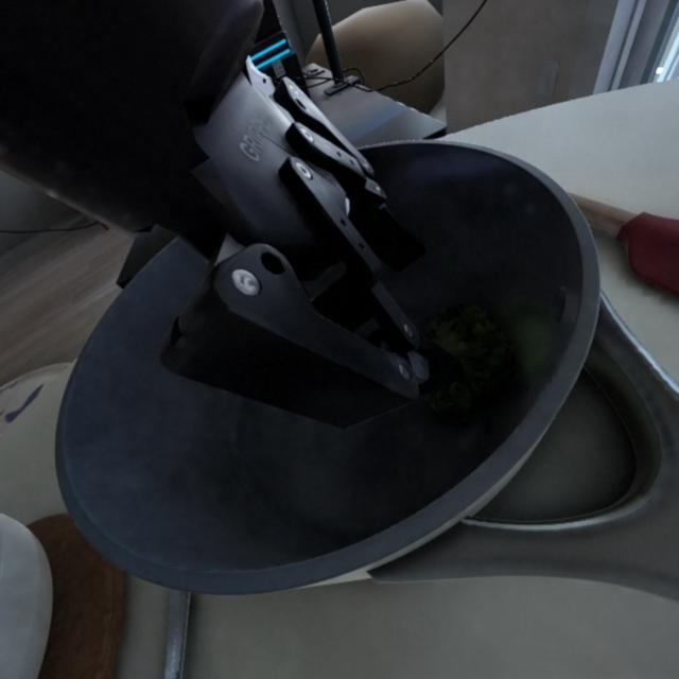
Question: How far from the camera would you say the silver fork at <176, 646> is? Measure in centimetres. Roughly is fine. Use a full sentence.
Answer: In this image, the depth of the silver fork at <176, 646> is roughly 15 centimetres.

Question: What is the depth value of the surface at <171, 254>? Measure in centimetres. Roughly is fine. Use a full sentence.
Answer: The depth at the surface at <171, 254> is 17 centimetres.

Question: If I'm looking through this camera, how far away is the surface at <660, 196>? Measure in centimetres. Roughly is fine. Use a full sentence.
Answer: From the viewpoint of this photo, the surface at <660, 196> is 23 centimetres away.

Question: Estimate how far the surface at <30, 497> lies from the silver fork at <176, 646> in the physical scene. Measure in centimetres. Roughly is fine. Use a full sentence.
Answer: The distance separating the silver fork at <176, 646> and the surface at <30, 497> is roughly 22 centimetres.

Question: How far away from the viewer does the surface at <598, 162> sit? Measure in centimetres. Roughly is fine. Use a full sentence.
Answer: In this image, the depth of the surface at <598, 162> is roughly 28 centimetres.

